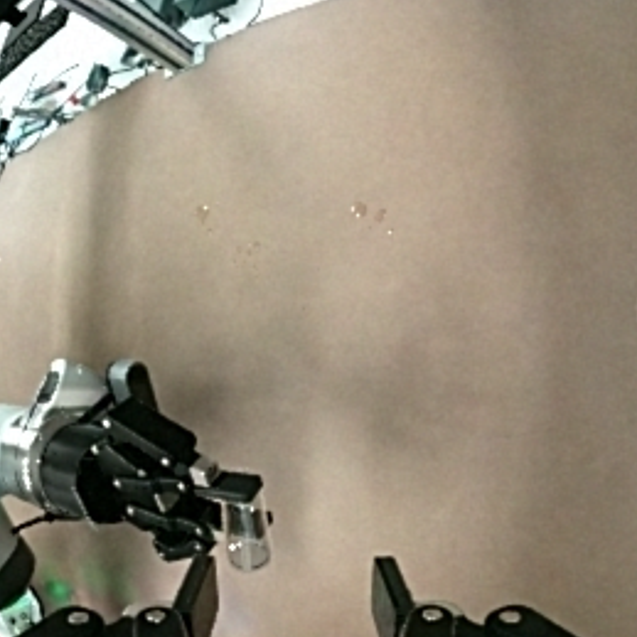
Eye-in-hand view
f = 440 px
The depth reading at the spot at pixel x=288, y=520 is forty-five centimetres.
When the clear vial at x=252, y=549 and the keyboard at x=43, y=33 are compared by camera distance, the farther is the keyboard.
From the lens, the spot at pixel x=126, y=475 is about twenty-six centimetres away.
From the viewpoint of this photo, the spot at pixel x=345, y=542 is forty-two centimetres away.
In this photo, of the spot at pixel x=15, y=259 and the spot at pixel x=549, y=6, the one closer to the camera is the spot at pixel x=549, y=6.
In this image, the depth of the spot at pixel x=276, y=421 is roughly forty-seven centimetres.
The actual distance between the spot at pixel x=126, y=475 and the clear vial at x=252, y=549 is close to eleven centimetres.
